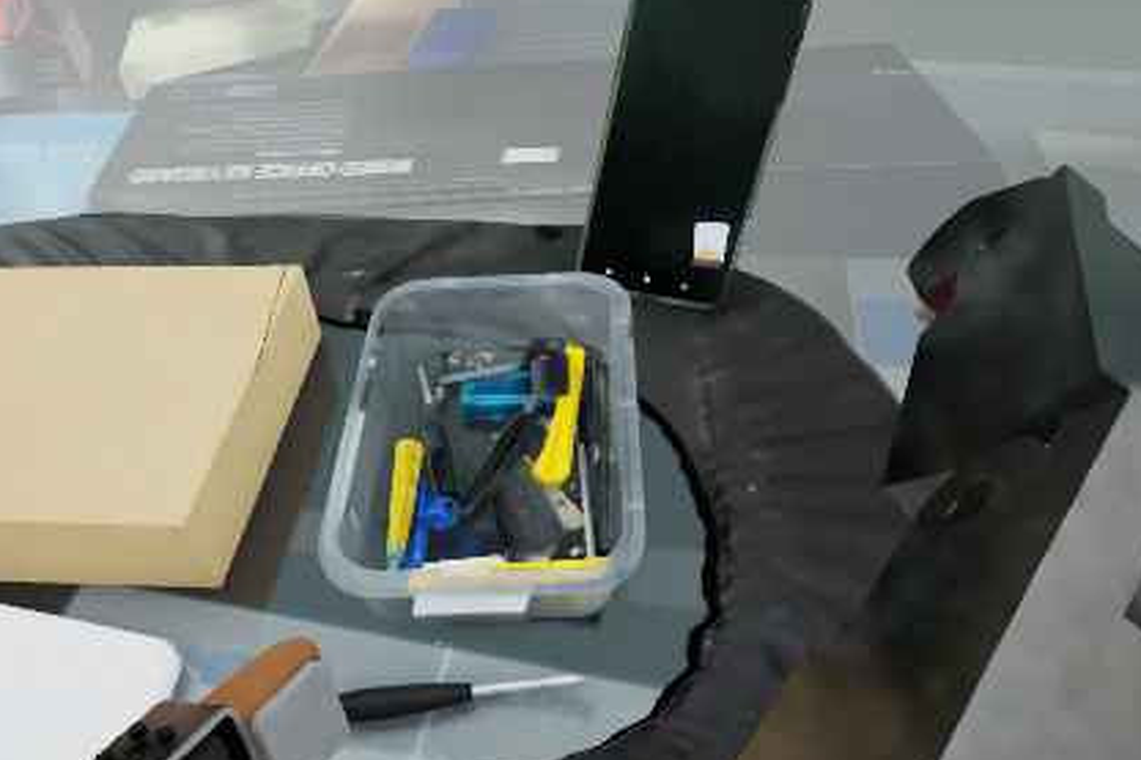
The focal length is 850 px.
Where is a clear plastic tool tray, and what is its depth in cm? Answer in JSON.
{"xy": [456, 314], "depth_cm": 41.2}
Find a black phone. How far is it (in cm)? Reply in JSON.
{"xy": [670, 160], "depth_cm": 40.9}
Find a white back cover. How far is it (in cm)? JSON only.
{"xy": [9, 720], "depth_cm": 30.8}
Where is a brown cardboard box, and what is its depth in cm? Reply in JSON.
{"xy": [100, 429], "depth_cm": 35.0}
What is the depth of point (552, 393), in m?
0.39
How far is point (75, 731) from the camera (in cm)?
30.4
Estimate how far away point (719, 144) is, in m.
0.40
